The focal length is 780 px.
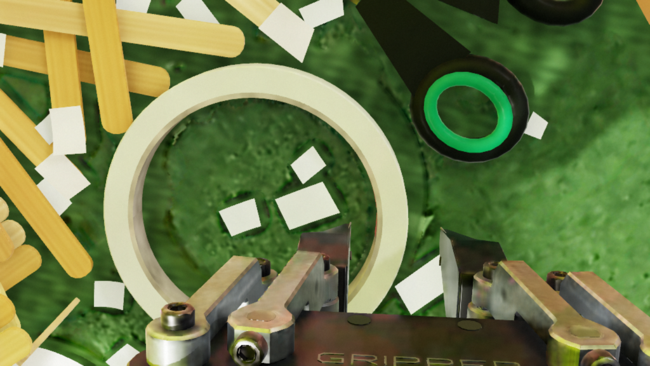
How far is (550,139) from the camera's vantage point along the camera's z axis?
245mm

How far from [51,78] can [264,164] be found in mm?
72

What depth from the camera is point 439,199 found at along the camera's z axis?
25.2 centimetres

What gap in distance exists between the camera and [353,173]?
25.1 centimetres

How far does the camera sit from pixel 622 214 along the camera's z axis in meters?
0.250

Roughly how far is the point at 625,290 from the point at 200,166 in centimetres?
14.5

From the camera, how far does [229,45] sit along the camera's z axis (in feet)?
0.787

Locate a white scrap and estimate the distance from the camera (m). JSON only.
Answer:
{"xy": [115, 298], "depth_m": 0.264}

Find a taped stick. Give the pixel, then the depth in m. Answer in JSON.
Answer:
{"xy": [266, 15], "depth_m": 0.239}

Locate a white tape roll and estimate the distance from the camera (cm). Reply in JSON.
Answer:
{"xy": [299, 86], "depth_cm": 23.5}

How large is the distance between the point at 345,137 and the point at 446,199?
0.040 m

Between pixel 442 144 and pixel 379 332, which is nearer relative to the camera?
pixel 379 332

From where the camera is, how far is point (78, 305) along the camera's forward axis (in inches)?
10.49

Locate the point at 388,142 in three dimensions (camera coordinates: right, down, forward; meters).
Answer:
(0.020, -0.013, 0.243)

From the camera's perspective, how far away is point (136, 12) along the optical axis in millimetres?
239

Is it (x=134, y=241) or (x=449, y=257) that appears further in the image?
(x=134, y=241)

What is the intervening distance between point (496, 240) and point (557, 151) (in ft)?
0.113

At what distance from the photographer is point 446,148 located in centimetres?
24.1

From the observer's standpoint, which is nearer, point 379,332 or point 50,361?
point 379,332

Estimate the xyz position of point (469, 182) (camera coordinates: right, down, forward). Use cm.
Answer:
(4.6, 0.0, 25.0)
